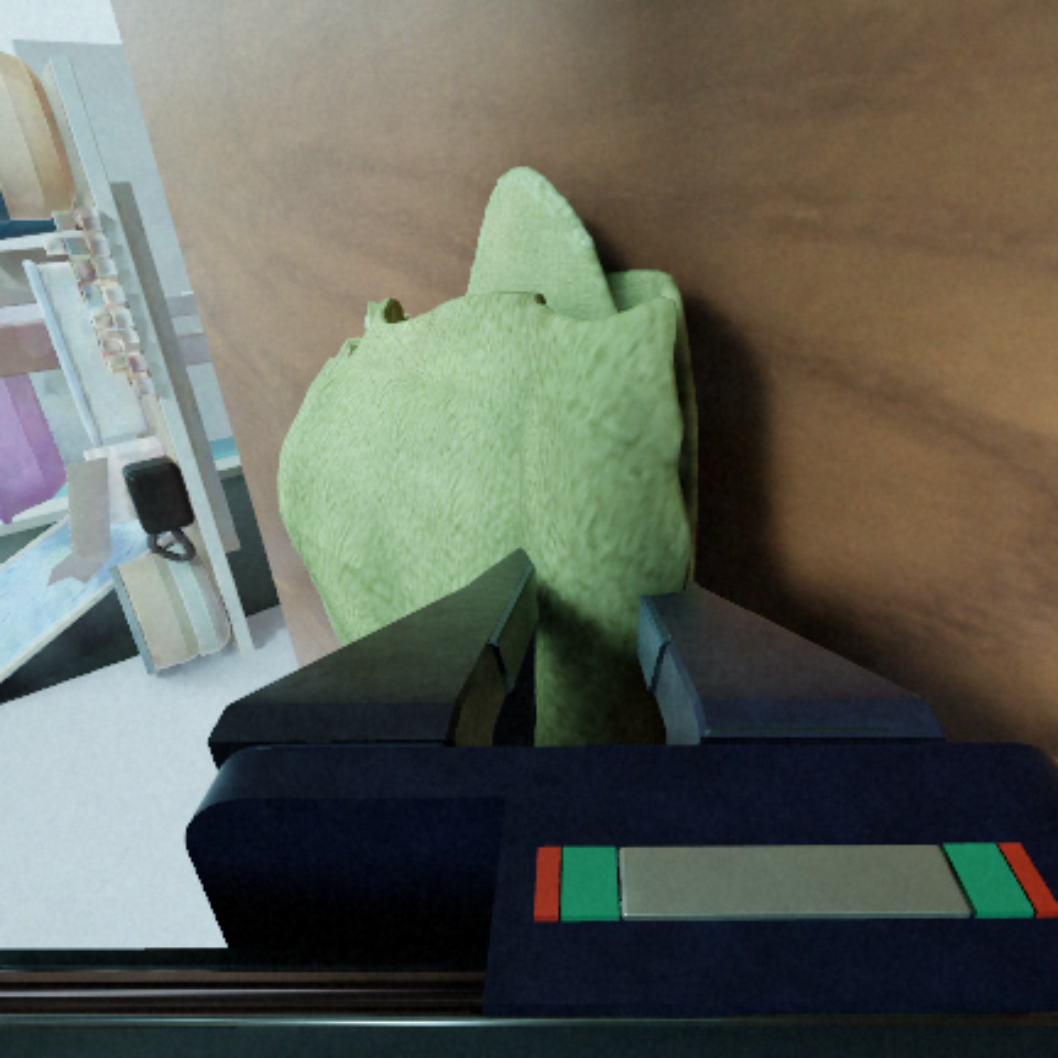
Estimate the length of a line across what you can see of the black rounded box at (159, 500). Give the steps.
Physical size ≈ 14.5 cm
Endpoints: (146, 460), (181, 562)
Size in the image = sqrt((181 - 146)^2 + (562 - 460)^2) = 108 px
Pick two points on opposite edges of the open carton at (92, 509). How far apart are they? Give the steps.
Physical size ≈ 20.9 cm
Endpoints: (61, 579), (125, 440)
Size in the image = sqrt((125 - 61)^2 + (579 - 440)^2) = 153 px
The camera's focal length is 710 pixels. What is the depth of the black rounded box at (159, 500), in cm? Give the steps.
Distance from the camera = focal length * physical size / size in the image = 710 * 14.5 / 108 = 95.3 cm
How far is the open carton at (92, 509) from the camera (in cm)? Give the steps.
Distance from the camera = focal length * physical size / size in the image = 710 * 20.9 / 153 = 97.0 cm
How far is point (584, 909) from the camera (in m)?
0.045
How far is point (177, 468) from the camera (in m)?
0.935
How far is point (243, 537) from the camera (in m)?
1.460
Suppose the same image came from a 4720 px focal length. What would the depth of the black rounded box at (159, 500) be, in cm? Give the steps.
Distance from the camera = focal length * physical size / size in the image = 4720 * 14.5 / 108 = 633.7 cm
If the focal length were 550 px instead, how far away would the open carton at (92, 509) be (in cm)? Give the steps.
Distance from the camera = focal length * physical size / size in the image = 550 * 20.9 / 153 = 75.1 cm
